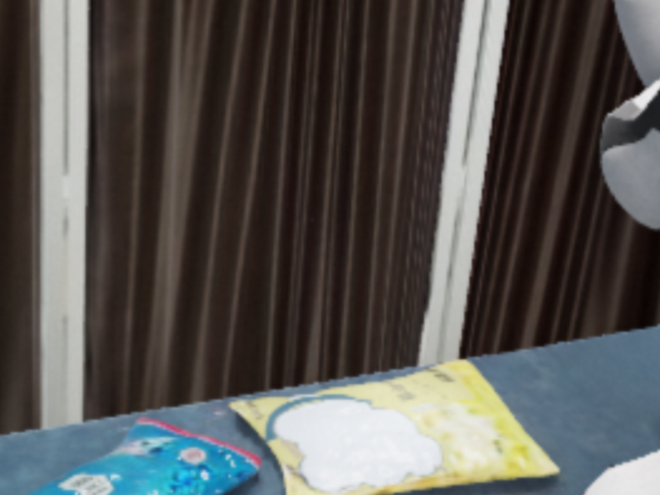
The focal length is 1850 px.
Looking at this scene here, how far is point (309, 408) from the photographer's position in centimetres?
166.2

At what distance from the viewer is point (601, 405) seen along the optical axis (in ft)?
5.772

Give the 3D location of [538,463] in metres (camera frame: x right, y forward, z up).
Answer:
(0.183, 1.630, -0.190)

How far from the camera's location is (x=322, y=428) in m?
1.630

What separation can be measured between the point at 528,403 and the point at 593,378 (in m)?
0.084

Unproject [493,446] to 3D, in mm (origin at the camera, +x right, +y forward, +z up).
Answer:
(143, 1625, -174)

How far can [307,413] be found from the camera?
5.427 feet

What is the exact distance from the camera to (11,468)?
1604mm

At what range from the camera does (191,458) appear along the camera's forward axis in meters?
1.582

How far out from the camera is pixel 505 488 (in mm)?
1633

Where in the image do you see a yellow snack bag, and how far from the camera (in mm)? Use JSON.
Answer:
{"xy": [327, 468], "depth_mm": 1585}

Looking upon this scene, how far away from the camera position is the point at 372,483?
1575mm
